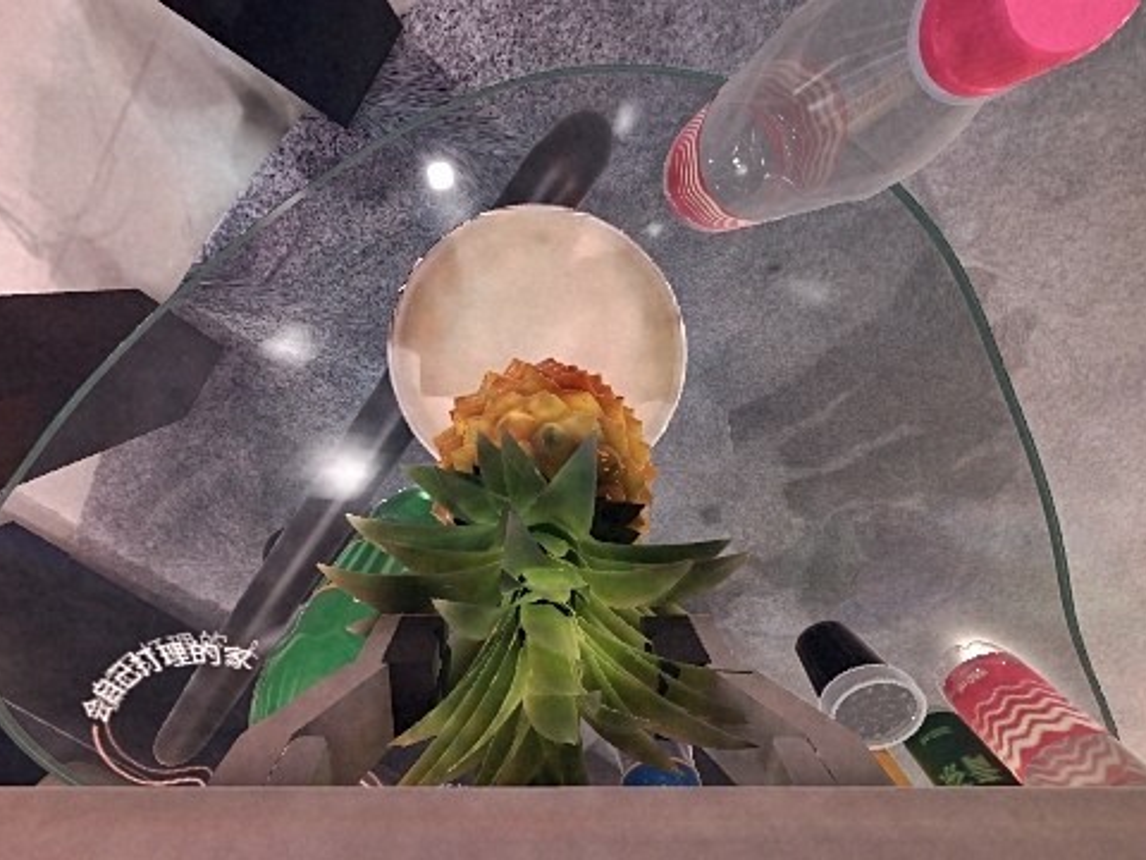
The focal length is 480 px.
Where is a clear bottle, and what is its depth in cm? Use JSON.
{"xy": [860, 70], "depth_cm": 12.3}
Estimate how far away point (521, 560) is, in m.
0.096
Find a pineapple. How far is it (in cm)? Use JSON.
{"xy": [535, 624], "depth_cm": 9.5}
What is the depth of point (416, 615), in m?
0.103
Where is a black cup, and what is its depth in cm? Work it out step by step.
Pixel: (832, 650)
Edge pixels: (802, 667), (861, 640)
Size in the image = √((861 - 802)² + (667 - 640)²) = 65 px
Real size ≈ 4.9 cm
Distance = focal length · real size / size in the image = 480 · 4.9 / 65 = 36.2 cm
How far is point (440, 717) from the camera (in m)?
0.086
